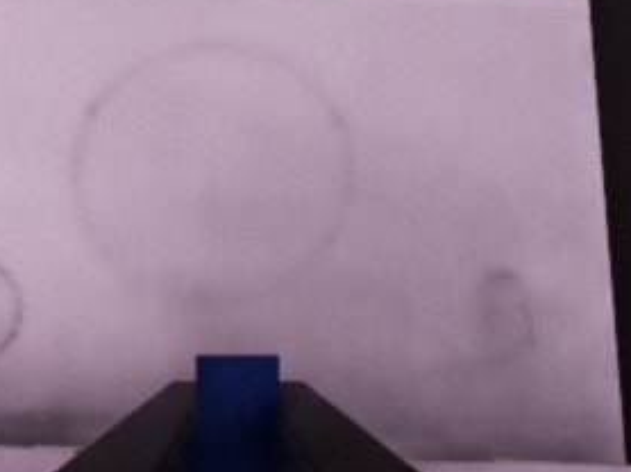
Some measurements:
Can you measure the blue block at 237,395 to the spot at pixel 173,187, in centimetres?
About 7.5 centimetres
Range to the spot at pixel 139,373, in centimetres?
About 15.7 centimetres
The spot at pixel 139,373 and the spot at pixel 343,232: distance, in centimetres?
About 5.4 centimetres
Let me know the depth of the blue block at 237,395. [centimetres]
About 10.4 centimetres
